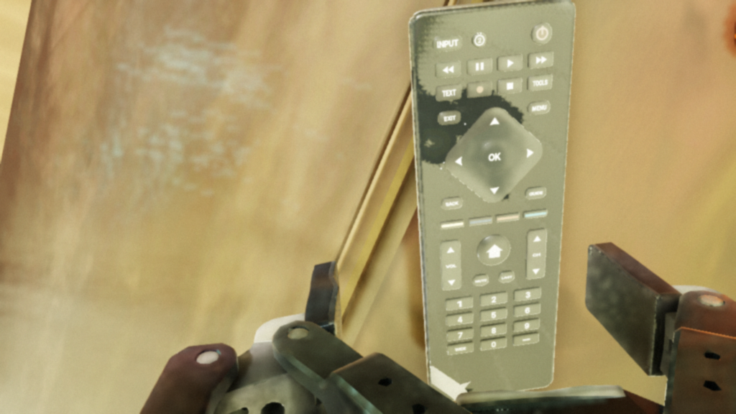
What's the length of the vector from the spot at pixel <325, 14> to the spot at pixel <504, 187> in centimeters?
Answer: 10.8 centimeters
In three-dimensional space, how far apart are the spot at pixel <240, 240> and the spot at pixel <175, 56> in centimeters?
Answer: 11.0 centimeters
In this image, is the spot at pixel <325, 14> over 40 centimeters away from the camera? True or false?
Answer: false
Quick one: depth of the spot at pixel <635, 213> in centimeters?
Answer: 23.5 centimeters
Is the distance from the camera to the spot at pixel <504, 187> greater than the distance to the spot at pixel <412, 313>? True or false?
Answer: false
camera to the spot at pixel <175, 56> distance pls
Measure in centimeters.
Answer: 29.0 centimeters
